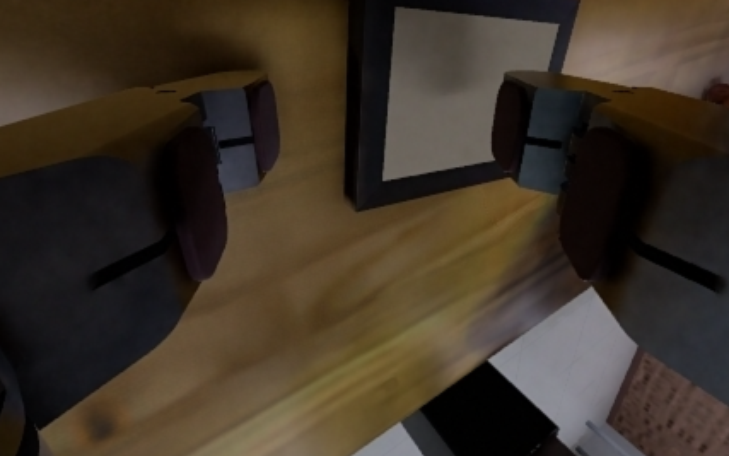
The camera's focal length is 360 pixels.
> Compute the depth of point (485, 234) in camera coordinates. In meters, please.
It's roughly 0.298 meters from the lens.
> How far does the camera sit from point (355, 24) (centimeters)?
The depth is 15.4 centimeters.
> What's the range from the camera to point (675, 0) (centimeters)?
Close to 29.1 centimeters.
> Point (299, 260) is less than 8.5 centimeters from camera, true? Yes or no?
no
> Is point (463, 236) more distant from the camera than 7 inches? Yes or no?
yes
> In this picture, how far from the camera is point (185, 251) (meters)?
Approximately 0.069 meters.
